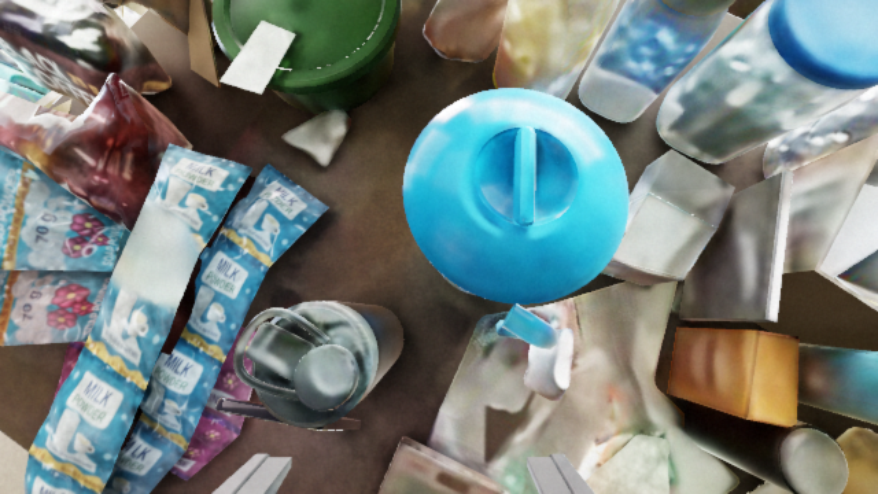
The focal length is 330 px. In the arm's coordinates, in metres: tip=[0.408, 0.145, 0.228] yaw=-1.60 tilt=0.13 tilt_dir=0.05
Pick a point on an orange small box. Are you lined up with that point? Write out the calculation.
Orange small box: pixel (740, 365)
Where the gripper would land: (432, 362)
Gap right in the image ≈ 0.260 m
Gap up in the image ≈ 0.011 m
Image right, in the arm's axes = (cos(yaw), sin(yaw)) = (cos(-1.60), sin(-1.60)) = (-0.029, -1.000)
Image up, in the arm's axes = (-sin(yaw), cos(yaw)) = (1.000, -0.029)
Move = gap right × image right + gap up × image up = 0.260 × (-0.029, -1.000) + 0.011 × (1.000, -0.029) = (0.003, -0.260) m
Target = tip + move = (0.408, 0.145) + (0.003, -0.260) = (0.411, -0.115) m
Distance to move = √(0.003² + (-0.260)²) = 0.260 m
Lined up (within 0.02 m)? 0.260 ≥ 0.02, so no
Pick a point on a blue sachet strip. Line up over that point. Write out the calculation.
Blue sachet strip: pixel (78, 438)
Where the gripper would land: (432, 362)
Gap right in the image ≈ -0.313 m
Gap up in the image ≈ -0.058 m
Image right, in the arm's axes = (cos(yaw), sin(yaw)) = (cos(-1.60), sin(-1.60)) = (-0.029, -1.000)
Image up, in the arm's axes = (-sin(yaw), cos(yaw)) = (1.000, -0.029)
Move = gap right × image right + gap up × image up = -0.313 × (-0.029, -1.000) + (-0.058) × (1.000, -0.029) = (-0.049, 0.315) m
Target = tip + move = (0.408, 0.145) + (-0.049, 0.315) = (0.359, 0.460) m
Distance to move = √((-0.049)² + 0.315²) = 0.319 m
Lined up to begin with (within 0.02 m)? 0.319 ≥ 0.02, so no
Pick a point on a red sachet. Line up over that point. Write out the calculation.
Red sachet: pixel (125, 142)
Where the gripper would land: (432, 362)
Gap right in the image ≈ -0.280 m
Gap up in the image ≈ 0.206 m
Image right, in the arm's axes = (cos(yaw), sin(yaw)) = (cos(-1.60), sin(-1.60)) = (-0.029, -1.000)
Image up, in the arm's axes = (-sin(yaw), cos(yaw)) = (1.000, -0.029)
Move = gap right × image right + gap up × image up = -0.280 × (-0.029, -1.000) + 0.206 × (1.000, -0.029) = (0.214, 0.274) m
Target = tip + move = (0.408, 0.145) + (0.214, 0.274) = (0.622, 0.419) m
Distance to move = √(0.214² + 0.274²) = 0.348 m
Lined up to begin with (within 0.02 m)? 0.348 ≥ 0.02, so no
